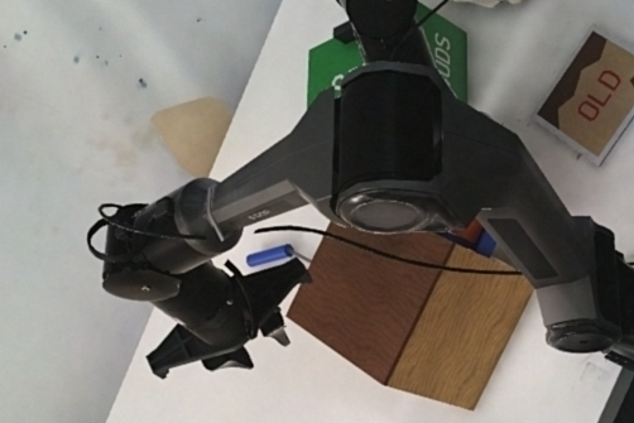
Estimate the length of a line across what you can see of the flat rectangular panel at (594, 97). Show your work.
True size ≈ 11.5 cm
Opposite edges: (565, 142), (630, 45)
Size in the image = √((630 - 565)² + (142 - 45)²) = 117 px
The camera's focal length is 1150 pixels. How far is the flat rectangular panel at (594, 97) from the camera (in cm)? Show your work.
Depth = focal length × true size / size in the image = 1150 × 11.5 / 117 = 113.0 cm
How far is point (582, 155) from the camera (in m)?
1.163
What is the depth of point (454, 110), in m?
0.720
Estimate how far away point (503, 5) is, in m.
1.293
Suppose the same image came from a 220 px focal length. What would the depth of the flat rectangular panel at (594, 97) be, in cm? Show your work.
Depth = focal length × true size / size in the image = 220 × 11.5 / 117 = 21.6 cm
